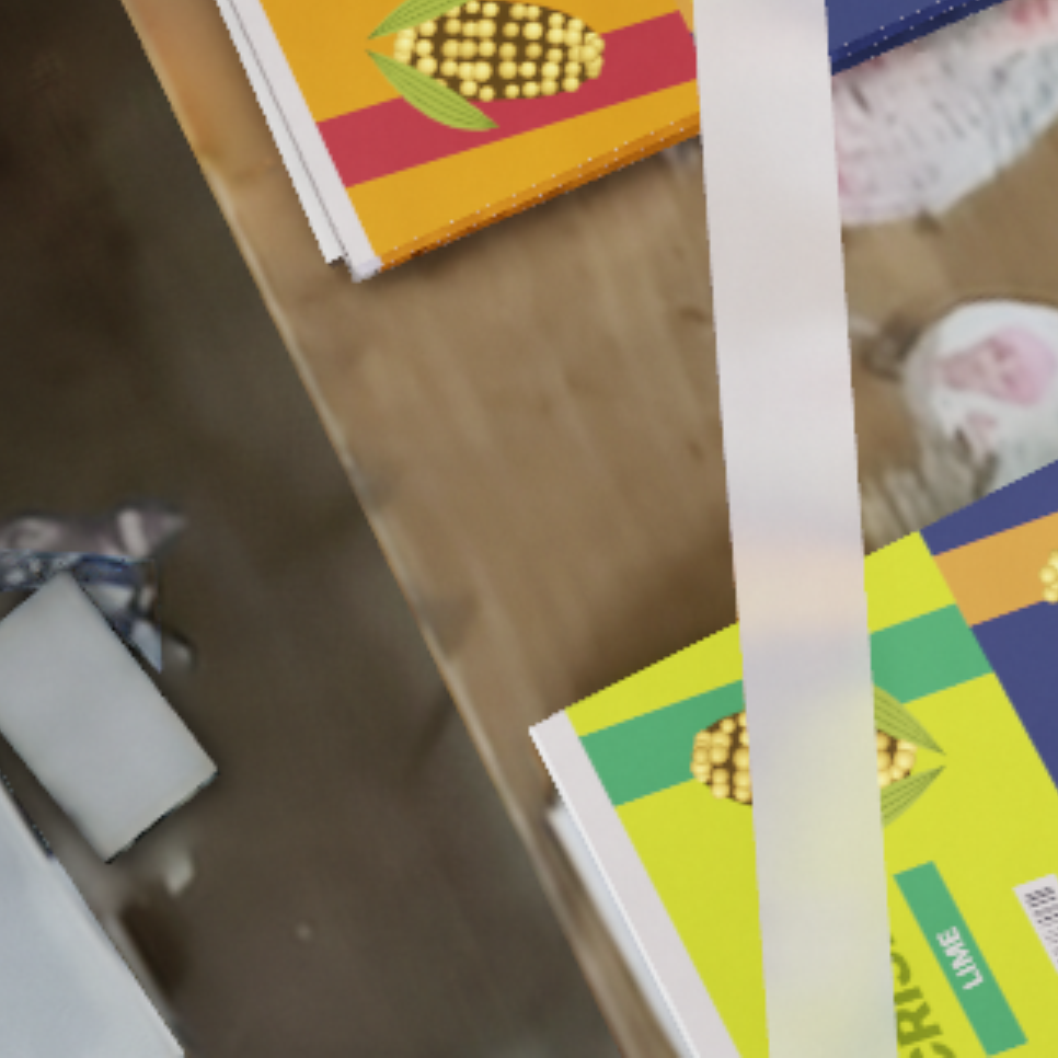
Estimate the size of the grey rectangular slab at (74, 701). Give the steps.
Actual size: about 15.3 cm
Endpoints: (6, 616), (167, 818)
Size in the image = sqrt((167 - 6)^2 + (818 - 616)^2) = 258 px
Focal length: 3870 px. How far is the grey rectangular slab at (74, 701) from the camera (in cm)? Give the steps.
Distance from the camera = focal length * actual size / size in the image = 3870 * 15.3 / 258 = 229.5 cm
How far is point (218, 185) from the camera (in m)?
1.578
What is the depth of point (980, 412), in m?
1.536
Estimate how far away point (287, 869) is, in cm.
223.6
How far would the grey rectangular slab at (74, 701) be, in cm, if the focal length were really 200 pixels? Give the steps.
Distance from the camera = focal length * actual size / size in the image = 200 * 15.3 / 258 = 11.9 cm
